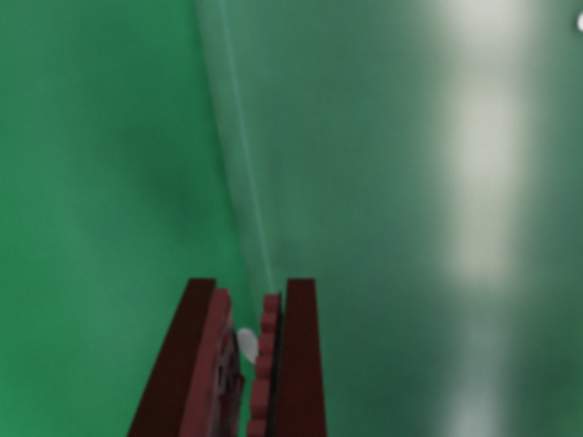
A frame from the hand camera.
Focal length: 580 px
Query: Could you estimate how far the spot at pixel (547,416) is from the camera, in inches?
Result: about 4.8 inches
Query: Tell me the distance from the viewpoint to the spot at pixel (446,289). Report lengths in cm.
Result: about 10.6 centimetres
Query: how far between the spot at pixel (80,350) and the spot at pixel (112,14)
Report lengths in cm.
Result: about 7.9 centimetres
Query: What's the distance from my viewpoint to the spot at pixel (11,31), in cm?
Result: about 9.0 centimetres
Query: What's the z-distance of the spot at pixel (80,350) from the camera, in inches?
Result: about 5.0 inches
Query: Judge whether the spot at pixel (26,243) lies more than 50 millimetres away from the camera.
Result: yes
